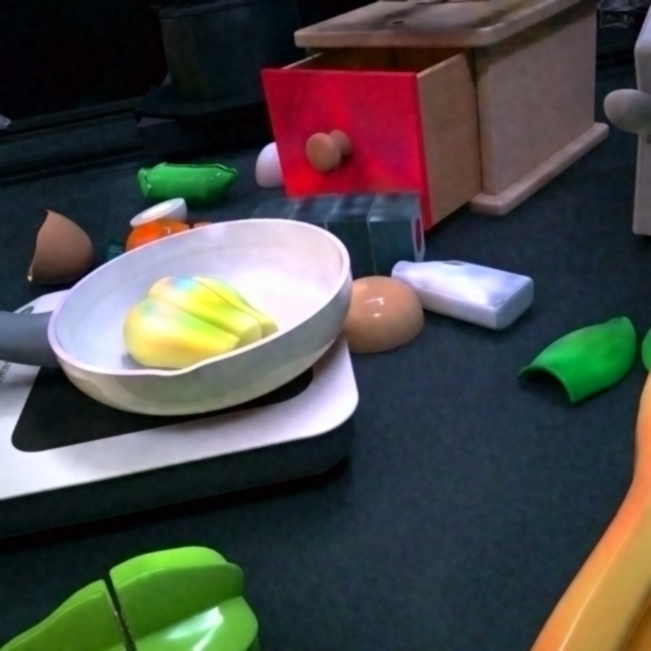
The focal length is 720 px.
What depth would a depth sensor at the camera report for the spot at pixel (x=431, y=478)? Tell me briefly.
Close to 0.258 meters.

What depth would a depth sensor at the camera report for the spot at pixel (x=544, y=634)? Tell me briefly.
Close to 0.060 meters.

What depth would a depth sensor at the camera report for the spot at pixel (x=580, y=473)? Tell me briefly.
Close to 0.248 meters.

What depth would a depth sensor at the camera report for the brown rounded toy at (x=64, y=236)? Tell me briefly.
Close to 0.437 meters.

